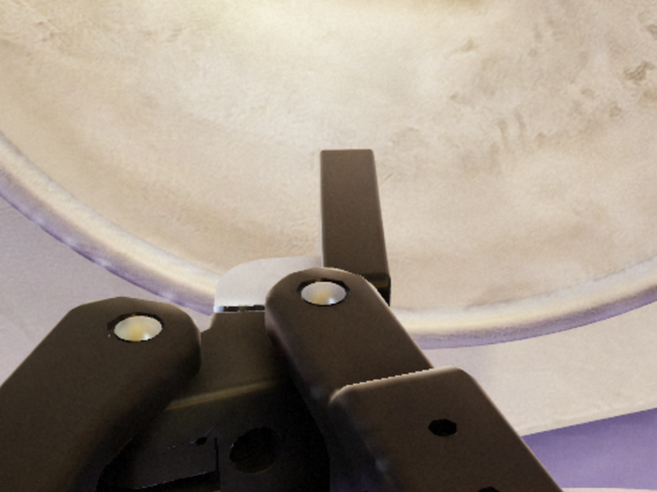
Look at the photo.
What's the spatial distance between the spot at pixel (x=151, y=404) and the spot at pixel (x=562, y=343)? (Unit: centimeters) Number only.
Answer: 23.0
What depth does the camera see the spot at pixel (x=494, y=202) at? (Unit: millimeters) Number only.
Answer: 254
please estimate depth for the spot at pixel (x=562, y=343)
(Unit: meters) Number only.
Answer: 0.327
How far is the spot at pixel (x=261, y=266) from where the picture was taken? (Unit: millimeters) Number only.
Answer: 140
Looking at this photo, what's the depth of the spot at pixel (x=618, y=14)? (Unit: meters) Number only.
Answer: 0.261
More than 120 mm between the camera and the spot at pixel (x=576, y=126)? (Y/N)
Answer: Y.
